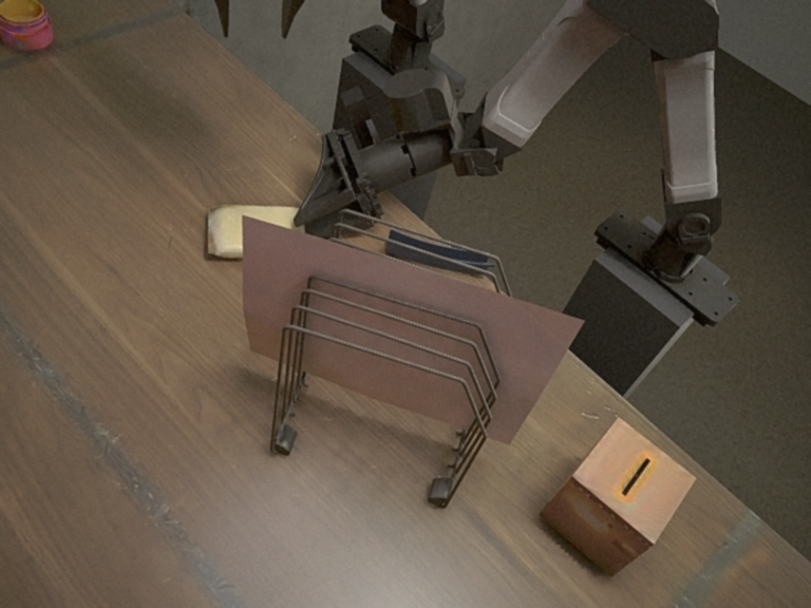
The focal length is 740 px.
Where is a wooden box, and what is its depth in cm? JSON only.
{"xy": [590, 514], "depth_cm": 68.4}
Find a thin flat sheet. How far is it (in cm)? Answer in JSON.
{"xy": [530, 355], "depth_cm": 62.1}
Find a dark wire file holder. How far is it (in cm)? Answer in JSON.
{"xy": [286, 435], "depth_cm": 72.3}
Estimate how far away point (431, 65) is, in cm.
116.1
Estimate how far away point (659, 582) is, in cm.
72.5
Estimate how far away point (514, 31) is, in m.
2.394
